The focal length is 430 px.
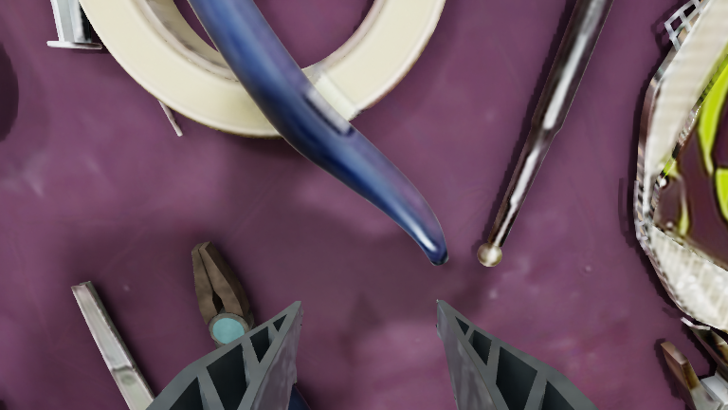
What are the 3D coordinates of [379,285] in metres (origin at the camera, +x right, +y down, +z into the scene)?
(0.007, 0.034, 0.182)

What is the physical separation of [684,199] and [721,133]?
0.025 meters

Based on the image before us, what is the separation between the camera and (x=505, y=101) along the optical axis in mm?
156

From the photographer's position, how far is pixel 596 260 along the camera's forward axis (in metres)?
0.178

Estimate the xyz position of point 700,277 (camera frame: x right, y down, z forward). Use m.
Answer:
(0.133, 0.029, 0.168)

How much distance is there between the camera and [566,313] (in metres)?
0.187

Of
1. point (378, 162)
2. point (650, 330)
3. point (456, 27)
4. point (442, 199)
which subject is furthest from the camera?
point (650, 330)

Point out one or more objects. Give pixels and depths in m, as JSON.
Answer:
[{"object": "blue handled pliers", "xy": [234, 317], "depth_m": 0.173}, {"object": "narrow off-white strip", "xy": [116, 363], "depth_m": 0.187}]

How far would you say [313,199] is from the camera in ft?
0.553

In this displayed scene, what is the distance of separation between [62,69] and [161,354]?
0.407 feet

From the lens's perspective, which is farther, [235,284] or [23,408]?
[23,408]

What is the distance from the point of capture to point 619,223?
0.172 m

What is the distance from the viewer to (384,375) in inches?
7.79

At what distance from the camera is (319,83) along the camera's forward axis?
130 mm

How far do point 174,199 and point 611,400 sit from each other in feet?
0.715

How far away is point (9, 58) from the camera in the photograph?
15.0cm

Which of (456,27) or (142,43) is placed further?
(456,27)

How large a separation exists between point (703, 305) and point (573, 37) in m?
0.122
